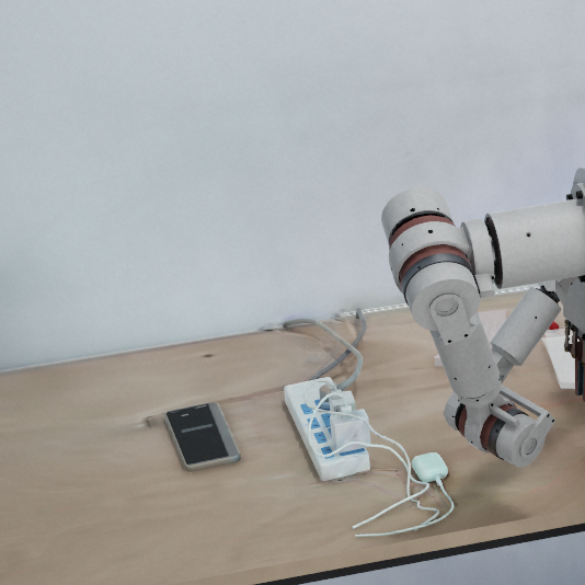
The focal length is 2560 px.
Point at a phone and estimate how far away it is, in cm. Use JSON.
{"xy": [213, 435], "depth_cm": 370.3}
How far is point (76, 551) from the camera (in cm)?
348.8
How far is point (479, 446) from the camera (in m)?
3.414
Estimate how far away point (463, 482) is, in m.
3.593
